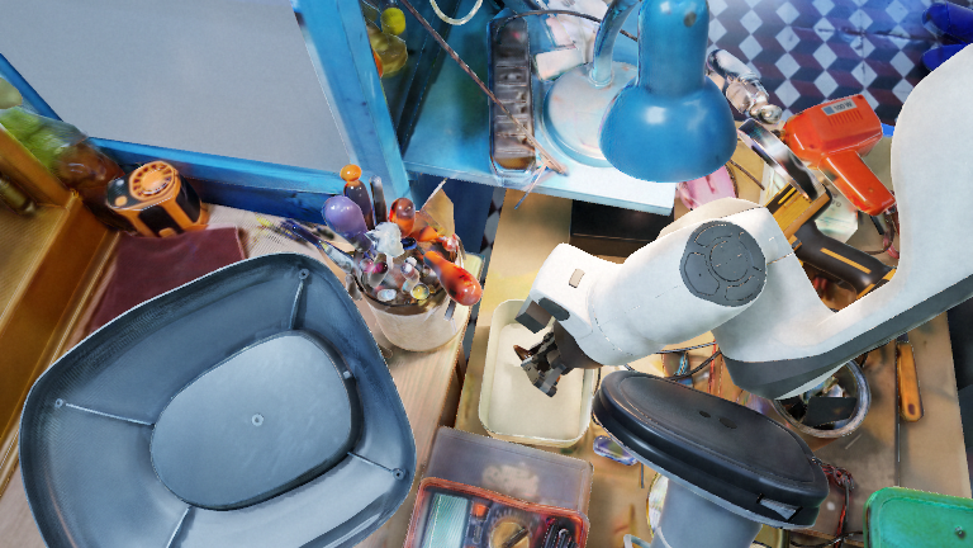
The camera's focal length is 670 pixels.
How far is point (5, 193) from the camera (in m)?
0.733
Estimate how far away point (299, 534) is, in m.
0.575
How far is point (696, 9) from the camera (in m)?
0.494
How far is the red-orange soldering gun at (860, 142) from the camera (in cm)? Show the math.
Real span ≈ 9.5 cm
Endpoints: (826, 177), (880, 122)
Span in the image = √((880 - 826)² + (177 - 122)²) = 77 px
Depth = focal length · real span / span in the image = 670 · 9.5 / 77 = 82.7 cm
